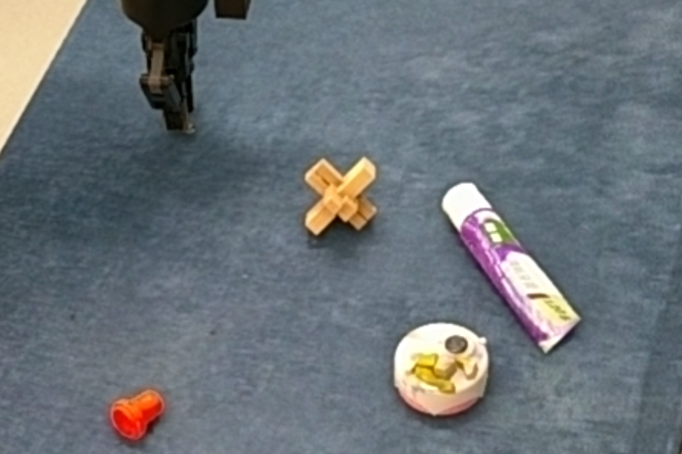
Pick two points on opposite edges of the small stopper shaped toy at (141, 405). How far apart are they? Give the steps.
Physical span ~ 4.0 cm
Opposite edges: (118, 429), (155, 392)
Span in pixels = sqrt((155 - 118)**2 + (429 - 392)**2) = 52 px
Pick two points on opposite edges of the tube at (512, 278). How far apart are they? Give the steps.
Physical span ~ 3.5 cm
Opposite edges: (499, 290), (533, 262)
Span in pixels = sqrt((533 - 499)**2 + (290 - 262)**2) = 44 px
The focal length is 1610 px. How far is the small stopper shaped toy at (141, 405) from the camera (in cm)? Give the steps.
Distance = focal length * physical span / span in pixels = 1610 * 4.0 / 52 = 123.8 cm
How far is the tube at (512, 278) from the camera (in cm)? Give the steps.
Distance = focal length * physical span / span in pixels = 1610 * 3.5 / 44 = 128.1 cm
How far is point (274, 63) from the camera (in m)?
1.498
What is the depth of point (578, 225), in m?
1.345
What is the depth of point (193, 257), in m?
1.357
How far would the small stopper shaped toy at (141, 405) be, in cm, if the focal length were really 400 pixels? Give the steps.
Distance = focal length * physical span / span in pixels = 400 * 4.0 / 52 = 30.8 cm
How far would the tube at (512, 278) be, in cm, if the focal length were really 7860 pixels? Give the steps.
Distance = focal length * physical span / span in pixels = 7860 * 3.5 / 44 = 625.2 cm
